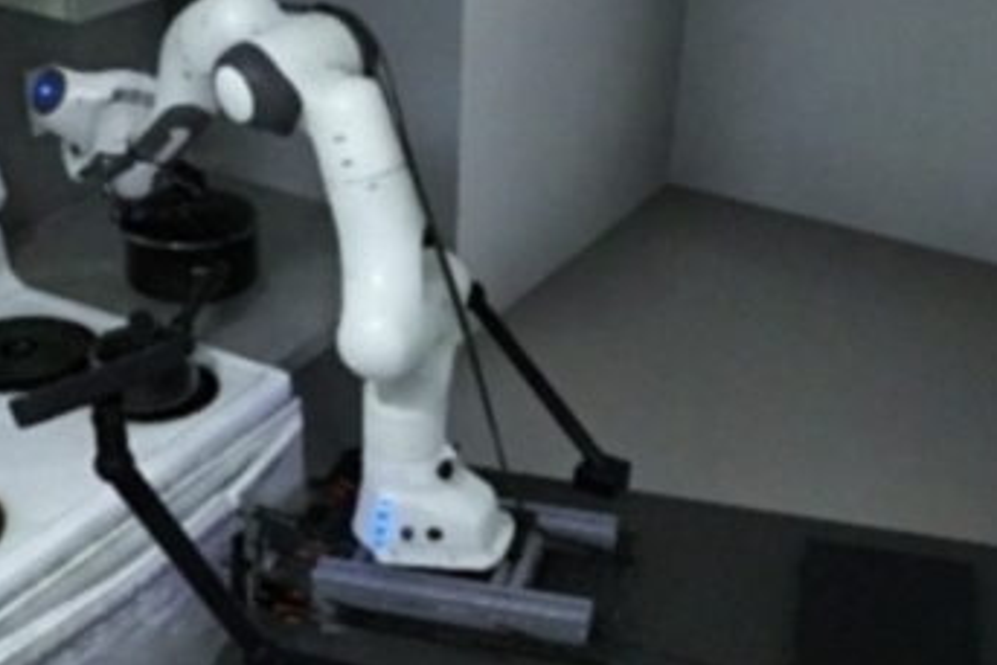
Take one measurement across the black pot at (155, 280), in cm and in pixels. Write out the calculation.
Physical span ≈ 21.9 cm
Opposite edges: (122, 271), (260, 262)
Span in pixels = sqrt((260 - 122)^2 + (271 - 262)^2) = 138 px
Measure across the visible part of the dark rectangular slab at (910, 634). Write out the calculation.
Physical span ≈ 25.0 cm
Opposite edges: (793, 616), (978, 645)
Span in pixels = sqrt((978 - 793)^2 + (645 - 616)^2) = 187 px
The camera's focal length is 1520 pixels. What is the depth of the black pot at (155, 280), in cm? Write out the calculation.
Distance from the camera = focal length * physical span / span in pixels = 1520 * 21.9 / 138 = 241.2 cm
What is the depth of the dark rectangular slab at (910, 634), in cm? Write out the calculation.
Distance from the camera = focal length * physical span / span in pixels = 1520 * 25.0 / 187 = 203.2 cm
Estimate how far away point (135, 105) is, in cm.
209.3
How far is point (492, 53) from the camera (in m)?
3.97
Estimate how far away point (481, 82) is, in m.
3.96
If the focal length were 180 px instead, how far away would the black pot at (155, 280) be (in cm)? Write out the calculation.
Distance from the camera = focal length * physical span / span in pixels = 180 * 21.9 / 138 = 28.6 cm
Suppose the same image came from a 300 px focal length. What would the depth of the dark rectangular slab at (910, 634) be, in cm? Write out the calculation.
Distance from the camera = focal length * physical span / span in pixels = 300 * 25.0 / 187 = 40.1 cm
